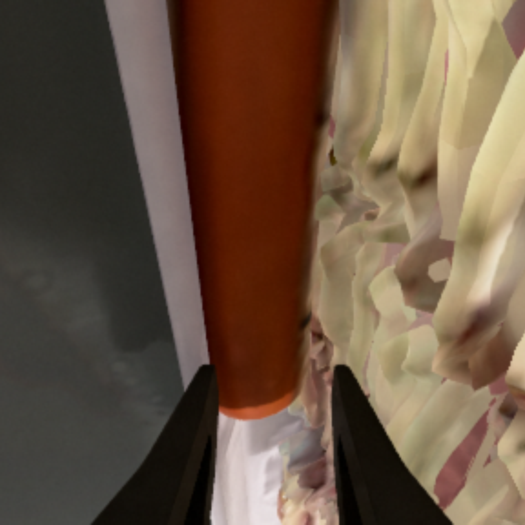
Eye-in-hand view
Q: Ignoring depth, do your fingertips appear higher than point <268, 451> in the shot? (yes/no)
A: Yes
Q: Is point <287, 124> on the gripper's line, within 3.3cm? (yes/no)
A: No
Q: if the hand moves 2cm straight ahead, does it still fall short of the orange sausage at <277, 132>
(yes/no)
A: No
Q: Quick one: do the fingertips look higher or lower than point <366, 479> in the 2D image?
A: Higher
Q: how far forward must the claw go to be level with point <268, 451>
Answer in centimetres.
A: 3.0cm
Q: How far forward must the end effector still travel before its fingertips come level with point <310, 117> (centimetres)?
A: 1.1cm
